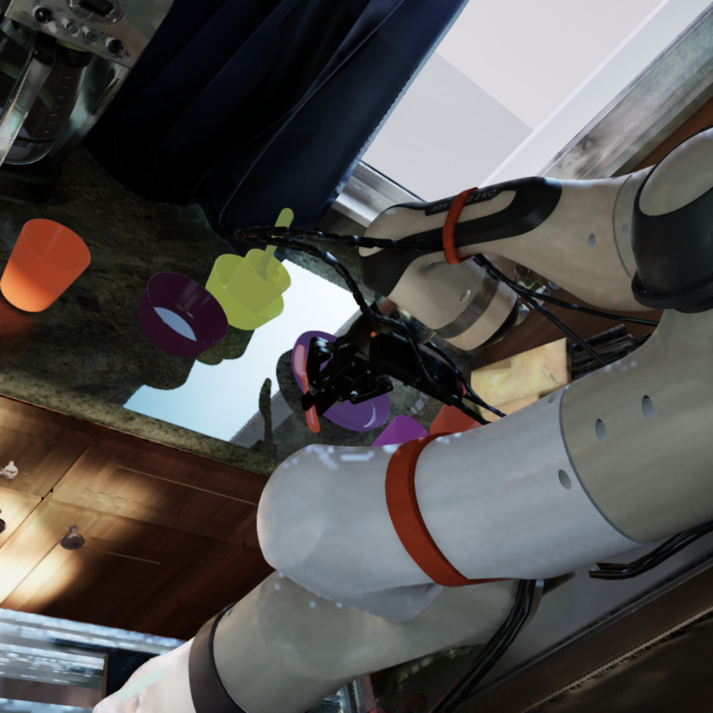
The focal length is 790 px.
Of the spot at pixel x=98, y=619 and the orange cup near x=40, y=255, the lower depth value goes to the orange cup near x=40, y=255.
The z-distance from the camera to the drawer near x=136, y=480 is 39.4 inches.
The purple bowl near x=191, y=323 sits 41.9 inches from the camera.
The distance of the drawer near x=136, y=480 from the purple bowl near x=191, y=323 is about 8.6 inches.
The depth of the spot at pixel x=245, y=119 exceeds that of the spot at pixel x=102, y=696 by 19.3 inches.
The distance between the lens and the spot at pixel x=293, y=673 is 24.7 inches.
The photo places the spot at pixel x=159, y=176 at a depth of 48.2 inches.
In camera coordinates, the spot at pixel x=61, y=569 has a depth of 44.2 inches.
